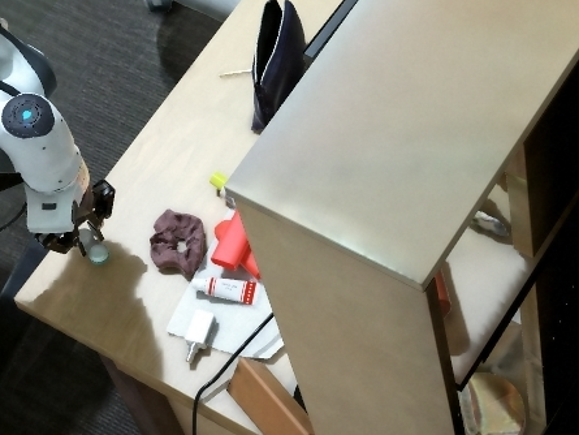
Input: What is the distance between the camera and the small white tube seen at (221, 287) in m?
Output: 2.79
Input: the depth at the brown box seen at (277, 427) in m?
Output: 2.65
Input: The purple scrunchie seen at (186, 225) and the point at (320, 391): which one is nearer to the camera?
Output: point at (320, 391)
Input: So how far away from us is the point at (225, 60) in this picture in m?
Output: 3.03
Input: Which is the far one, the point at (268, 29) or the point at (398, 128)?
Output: point at (268, 29)
